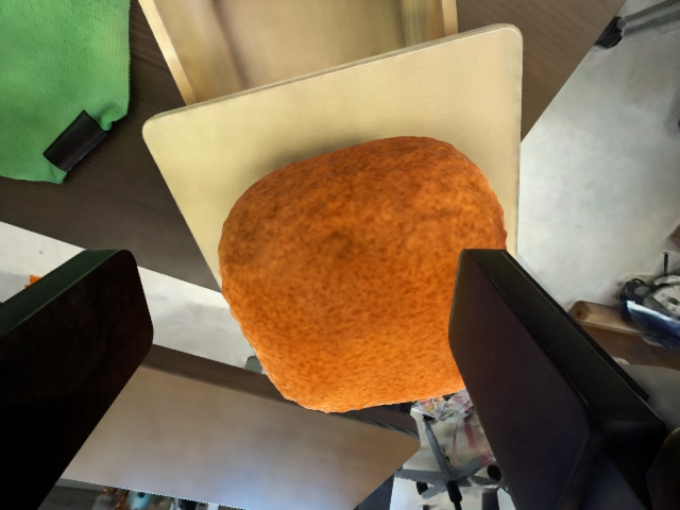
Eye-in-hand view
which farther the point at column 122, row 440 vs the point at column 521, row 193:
the point at column 521, row 193
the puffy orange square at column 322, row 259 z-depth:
10.1 cm
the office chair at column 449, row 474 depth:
168.0 cm
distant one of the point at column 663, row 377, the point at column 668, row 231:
the point at column 668, row 231
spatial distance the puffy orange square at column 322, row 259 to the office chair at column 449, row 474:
194.7 cm
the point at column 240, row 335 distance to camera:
135.7 cm
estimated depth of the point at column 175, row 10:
15.0 cm
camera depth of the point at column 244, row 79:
22.4 cm
